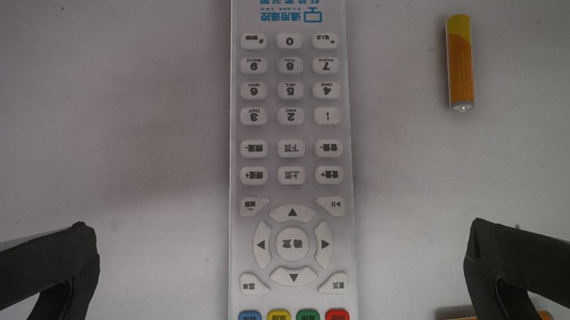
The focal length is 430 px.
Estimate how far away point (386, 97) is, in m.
0.192
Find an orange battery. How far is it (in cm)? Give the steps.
Position in the image: (460, 51)
Opposite edges: (457, 14), (462, 111)
Size in the image = sqrt((462 - 457)^2 + (111 - 14)^2) = 97 px
Real size ≈ 4.5 cm
Distance = focal length * real size / size in the image = 430 * 4.5 / 97 = 19.9 cm
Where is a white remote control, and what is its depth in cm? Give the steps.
Position in the image: (271, 219)
Opposite edges: (229, 181), (352, 181)
Size in the image = 352 - 229 = 123 px
Real size ≈ 4.7 cm
Distance = focal length * real size / size in the image = 430 * 4.7 / 123 = 16.4 cm
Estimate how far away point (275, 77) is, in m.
0.171
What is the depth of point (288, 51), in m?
0.173
